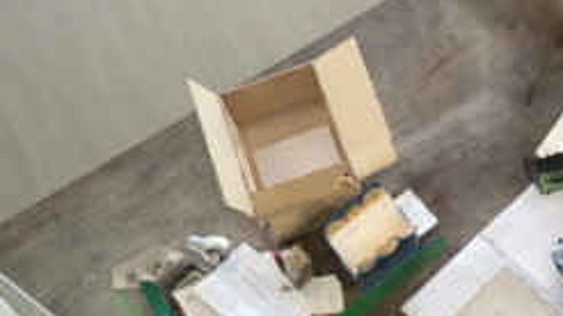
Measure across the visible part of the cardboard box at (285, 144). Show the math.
Real size ≈ 34.8 cm
Endpoints: (215, 167), (381, 115)
Size in pixels = sqrt((381 - 215)^2 + (167 - 115)^2) = 174 px
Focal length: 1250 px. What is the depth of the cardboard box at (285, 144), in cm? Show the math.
Depth = focal length * real size / size in pixels = 1250 * 34.8 / 174 = 250.0 cm
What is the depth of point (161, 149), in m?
2.765
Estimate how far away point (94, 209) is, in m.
2.738
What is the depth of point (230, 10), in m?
3.977
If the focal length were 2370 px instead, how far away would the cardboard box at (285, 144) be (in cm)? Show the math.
Depth = focal length * real size / size in pixels = 2370 * 34.8 / 174 = 474.0 cm
